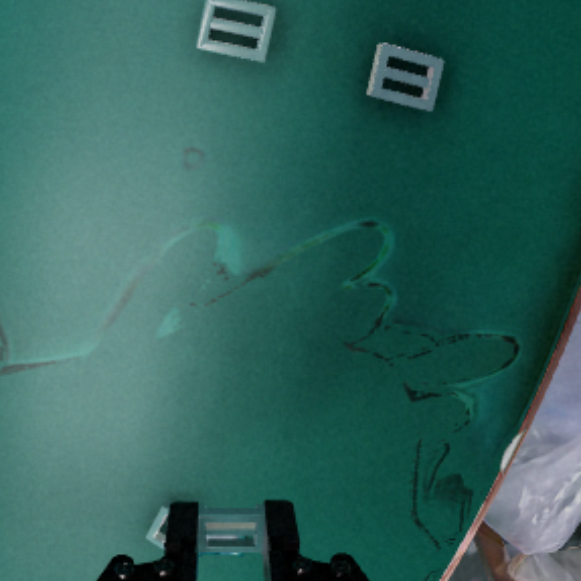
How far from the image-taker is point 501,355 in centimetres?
21.2

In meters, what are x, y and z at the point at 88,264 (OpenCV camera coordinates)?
(-0.063, -0.008, 0.183)

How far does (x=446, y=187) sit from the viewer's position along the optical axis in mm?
187

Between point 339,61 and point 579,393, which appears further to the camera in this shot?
point 579,393

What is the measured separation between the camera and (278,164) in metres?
0.18

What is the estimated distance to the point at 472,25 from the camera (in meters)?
0.17

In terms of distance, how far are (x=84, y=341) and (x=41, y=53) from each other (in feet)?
0.30

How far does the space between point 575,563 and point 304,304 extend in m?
1.14

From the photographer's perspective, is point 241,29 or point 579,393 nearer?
point 241,29

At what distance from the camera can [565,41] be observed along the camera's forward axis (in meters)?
0.17

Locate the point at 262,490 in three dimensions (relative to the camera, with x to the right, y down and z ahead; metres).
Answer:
(-0.010, 0.076, 0.224)

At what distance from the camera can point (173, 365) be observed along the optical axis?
0.655 ft

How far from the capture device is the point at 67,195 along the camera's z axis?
17.5 centimetres

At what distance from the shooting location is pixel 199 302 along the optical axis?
0.19 m

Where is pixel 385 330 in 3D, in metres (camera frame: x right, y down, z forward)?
(0.032, 0.014, 0.203)

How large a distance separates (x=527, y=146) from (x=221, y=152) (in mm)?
97

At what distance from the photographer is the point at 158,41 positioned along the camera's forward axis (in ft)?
0.53

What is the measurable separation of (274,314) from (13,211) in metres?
0.09

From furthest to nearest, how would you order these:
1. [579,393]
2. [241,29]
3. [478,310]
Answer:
[579,393]
[478,310]
[241,29]

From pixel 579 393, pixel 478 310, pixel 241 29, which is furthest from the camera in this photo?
pixel 579 393

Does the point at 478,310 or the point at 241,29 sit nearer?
the point at 241,29

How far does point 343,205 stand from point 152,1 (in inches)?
3.26

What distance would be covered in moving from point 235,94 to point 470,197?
80 mm
